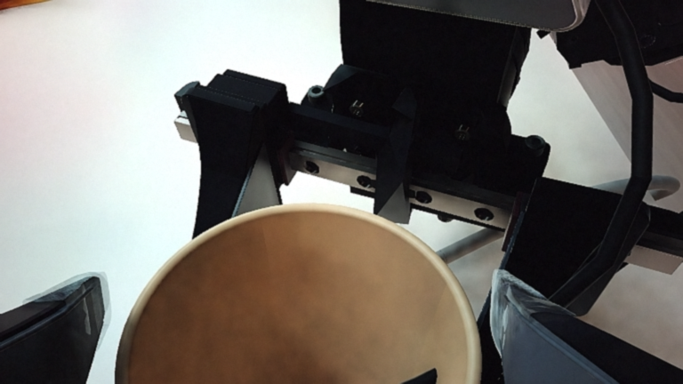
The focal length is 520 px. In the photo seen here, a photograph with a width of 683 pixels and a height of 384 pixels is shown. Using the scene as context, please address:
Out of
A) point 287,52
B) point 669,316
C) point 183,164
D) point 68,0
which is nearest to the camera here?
point 669,316

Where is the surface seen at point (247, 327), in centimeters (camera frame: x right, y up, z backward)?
(-2.8, -4.1, -15.7)

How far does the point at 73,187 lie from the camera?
0.938ft

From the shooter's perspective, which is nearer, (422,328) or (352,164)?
(422,328)

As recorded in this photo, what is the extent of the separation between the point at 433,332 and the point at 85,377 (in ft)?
0.260

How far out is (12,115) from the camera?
0.330 metres

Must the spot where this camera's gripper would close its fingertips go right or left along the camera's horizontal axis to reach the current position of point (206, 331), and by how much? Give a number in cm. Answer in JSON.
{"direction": "left", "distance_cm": 2.8}

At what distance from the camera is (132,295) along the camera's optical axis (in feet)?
0.780

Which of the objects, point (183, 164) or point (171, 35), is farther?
point (171, 35)

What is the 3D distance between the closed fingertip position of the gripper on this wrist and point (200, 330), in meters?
0.043

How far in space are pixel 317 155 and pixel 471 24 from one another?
0.067 m

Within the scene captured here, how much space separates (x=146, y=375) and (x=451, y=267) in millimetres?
166

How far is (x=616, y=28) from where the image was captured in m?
0.115

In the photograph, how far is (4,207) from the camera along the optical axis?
0.902 ft

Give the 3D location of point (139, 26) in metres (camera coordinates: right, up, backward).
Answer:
(-0.160, 0.131, -0.410)

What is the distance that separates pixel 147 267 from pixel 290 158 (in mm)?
111

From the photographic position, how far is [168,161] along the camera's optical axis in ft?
0.988

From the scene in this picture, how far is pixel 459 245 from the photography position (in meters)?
0.237

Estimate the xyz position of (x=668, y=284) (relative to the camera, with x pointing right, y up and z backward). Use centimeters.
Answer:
(15.4, -4.3, -24.4)

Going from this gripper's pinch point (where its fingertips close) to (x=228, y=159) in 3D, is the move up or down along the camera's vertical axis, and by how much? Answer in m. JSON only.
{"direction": "up", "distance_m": 0.034}

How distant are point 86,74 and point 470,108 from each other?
30.4 centimetres

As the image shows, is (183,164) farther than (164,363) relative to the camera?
Yes

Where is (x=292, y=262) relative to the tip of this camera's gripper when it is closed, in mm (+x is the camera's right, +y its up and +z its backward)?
(-5, 4, -38)

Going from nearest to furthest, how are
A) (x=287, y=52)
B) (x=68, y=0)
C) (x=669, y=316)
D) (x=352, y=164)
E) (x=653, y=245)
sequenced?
(x=653, y=245), (x=352, y=164), (x=669, y=316), (x=287, y=52), (x=68, y=0)

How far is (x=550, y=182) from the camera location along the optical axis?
0.132m

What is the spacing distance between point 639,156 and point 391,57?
2.94 inches

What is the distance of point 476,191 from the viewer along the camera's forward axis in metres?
0.164
